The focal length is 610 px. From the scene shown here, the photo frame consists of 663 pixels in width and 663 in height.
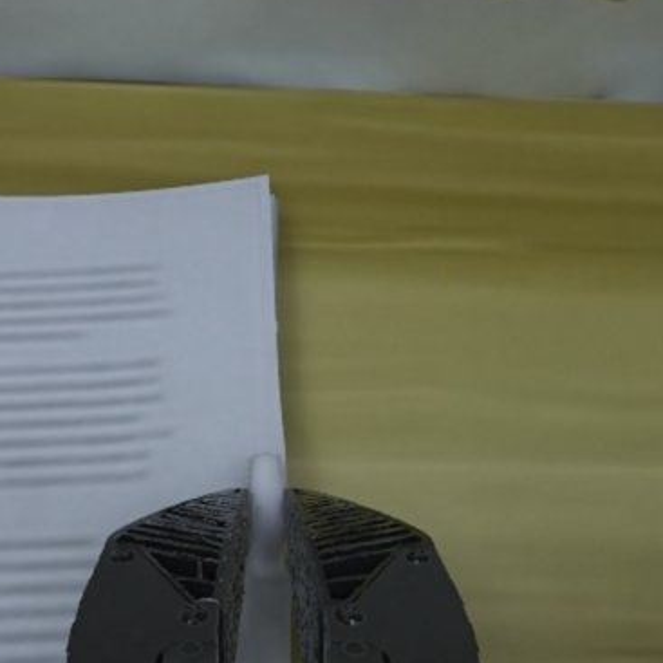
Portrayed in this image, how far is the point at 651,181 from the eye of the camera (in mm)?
301

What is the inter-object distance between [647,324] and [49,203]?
0.24 metres

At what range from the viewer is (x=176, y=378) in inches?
7.98

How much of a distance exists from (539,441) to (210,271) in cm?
13.7

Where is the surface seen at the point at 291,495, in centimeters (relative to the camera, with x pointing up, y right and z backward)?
(-4.3, -1.1, -15.7)

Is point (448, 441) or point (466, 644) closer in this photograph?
point (466, 644)

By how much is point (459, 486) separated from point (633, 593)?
0.07 metres

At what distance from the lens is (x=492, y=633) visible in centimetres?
20.4

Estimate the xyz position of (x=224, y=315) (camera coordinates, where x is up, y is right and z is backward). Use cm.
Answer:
(0.6, -3.9, -21.5)

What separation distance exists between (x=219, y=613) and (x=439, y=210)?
0.703 feet

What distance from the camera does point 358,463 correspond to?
0.22 m

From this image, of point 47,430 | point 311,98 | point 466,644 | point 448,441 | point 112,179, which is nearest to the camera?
point 466,644

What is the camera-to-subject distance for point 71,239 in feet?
0.73

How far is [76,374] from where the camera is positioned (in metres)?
0.20

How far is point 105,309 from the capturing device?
21.2 cm

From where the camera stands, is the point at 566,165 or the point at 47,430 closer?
the point at 47,430

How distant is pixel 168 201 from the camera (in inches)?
9.24

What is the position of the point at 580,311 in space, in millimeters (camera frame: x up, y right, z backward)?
(8, 100, -264)

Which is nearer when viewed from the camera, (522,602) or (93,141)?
(522,602)

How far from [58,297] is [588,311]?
0.687 ft

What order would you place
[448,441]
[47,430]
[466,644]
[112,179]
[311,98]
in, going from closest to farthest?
1. [466,644]
2. [47,430]
3. [448,441]
4. [112,179]
5. [311,98]

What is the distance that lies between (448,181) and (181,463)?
177mm

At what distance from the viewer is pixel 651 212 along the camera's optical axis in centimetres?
29.3
